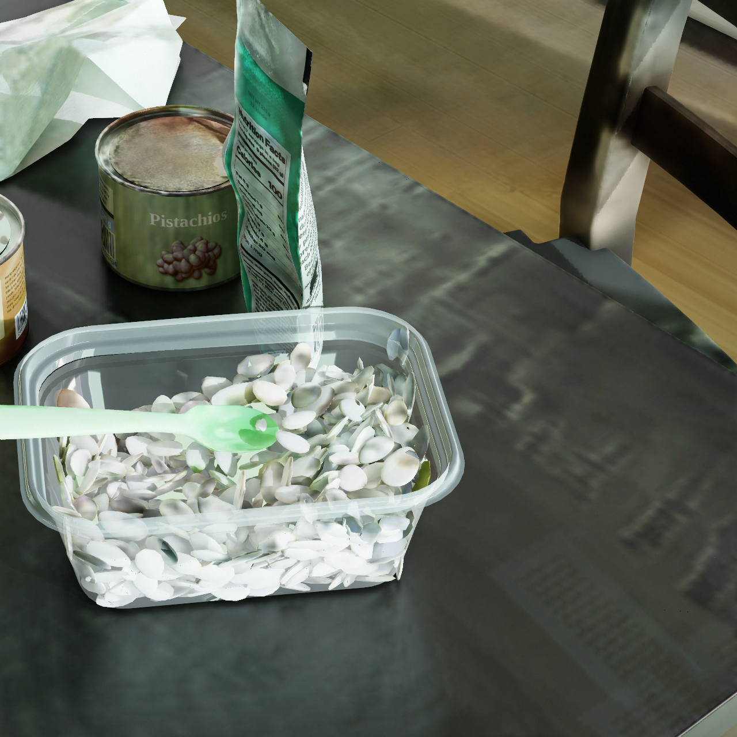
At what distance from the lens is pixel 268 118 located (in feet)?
3.305

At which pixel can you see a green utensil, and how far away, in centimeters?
[205,419], 100.7 centimeters

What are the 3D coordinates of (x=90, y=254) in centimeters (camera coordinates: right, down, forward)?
(-14.7, -6.0, 118.6)

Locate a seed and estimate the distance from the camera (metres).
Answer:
(398, 464), 0.973 metres

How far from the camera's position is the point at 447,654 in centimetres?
96.1

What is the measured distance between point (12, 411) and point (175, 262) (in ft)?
0.692

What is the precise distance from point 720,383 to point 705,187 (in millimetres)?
517

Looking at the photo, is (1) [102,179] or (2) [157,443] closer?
(2) [157,443]

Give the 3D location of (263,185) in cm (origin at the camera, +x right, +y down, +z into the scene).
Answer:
(-4.8, -8.4, 103.5)

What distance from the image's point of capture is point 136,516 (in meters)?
0.985

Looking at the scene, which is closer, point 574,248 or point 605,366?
point 605,366

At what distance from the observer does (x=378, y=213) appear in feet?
4.026

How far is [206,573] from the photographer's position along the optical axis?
3.149ft

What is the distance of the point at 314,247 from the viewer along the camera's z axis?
1074 millimetres

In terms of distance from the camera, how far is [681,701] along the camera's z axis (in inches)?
37.20

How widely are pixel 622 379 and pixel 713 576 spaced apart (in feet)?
0.475

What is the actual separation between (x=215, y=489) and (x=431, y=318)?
19.7 cm

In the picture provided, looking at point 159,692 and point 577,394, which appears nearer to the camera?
point 159,692

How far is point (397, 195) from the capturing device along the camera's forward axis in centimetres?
124.2
